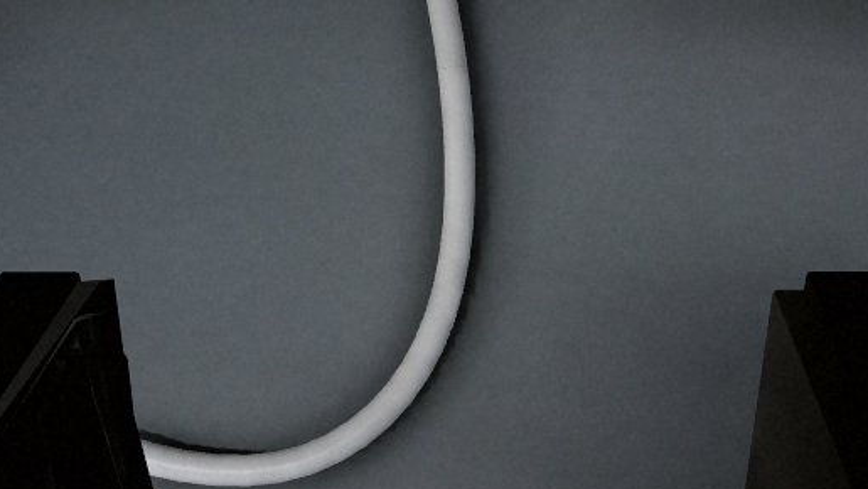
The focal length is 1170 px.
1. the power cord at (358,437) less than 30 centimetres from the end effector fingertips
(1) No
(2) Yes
(2)
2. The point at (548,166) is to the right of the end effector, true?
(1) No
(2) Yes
(2)
